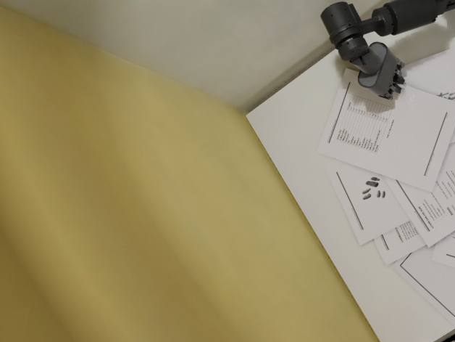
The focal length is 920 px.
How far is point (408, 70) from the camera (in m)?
2.14
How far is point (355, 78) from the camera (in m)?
2.18
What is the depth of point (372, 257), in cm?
212.4
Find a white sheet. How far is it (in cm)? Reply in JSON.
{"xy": [412, 150], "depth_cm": 210.2}
